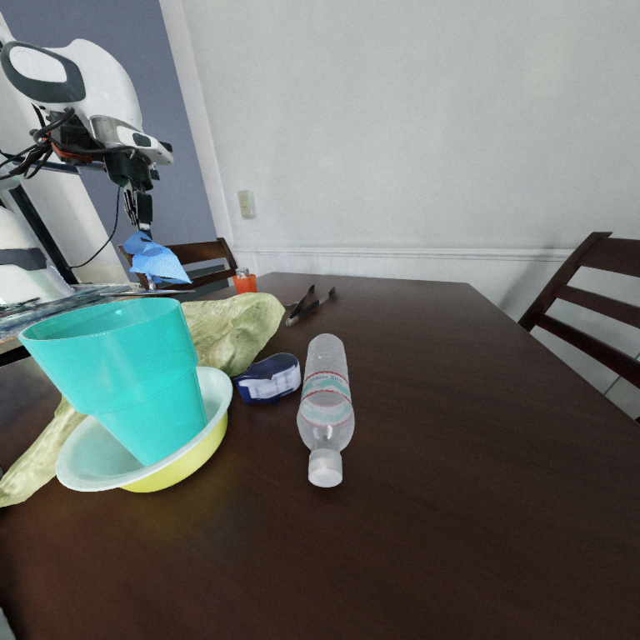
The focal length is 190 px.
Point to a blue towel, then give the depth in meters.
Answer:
(148, 250), 0.475 meters

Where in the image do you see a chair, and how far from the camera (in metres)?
[628, 252], 0.448 metres

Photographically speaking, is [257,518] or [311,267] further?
[311,267]

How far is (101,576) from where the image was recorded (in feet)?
0.444

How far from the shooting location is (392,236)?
0.827 meters

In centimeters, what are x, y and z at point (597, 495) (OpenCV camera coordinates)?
(24.9, 15.8, 16.7)

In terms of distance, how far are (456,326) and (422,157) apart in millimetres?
662

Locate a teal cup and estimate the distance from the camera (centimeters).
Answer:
(133, 356), 13.0 centimeters

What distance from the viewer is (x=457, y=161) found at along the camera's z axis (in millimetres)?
657

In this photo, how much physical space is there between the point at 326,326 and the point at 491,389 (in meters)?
0.321

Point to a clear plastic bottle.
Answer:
[328,401]

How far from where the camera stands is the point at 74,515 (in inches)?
6.51

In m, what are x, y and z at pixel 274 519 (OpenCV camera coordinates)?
(-0.039, 0.171, 0.159)

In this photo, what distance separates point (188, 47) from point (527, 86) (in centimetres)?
130.8

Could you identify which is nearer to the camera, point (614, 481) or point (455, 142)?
point (614, 481)

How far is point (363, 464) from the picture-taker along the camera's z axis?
194 millimetres

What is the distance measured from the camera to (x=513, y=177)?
0.624 meters

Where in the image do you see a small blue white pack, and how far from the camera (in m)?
[261,383], 0.246 m

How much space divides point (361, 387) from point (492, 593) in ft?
0.621

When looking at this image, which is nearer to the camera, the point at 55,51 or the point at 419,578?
the point at 419,578

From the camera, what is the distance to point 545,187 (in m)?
0.607

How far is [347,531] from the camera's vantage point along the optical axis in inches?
5.97
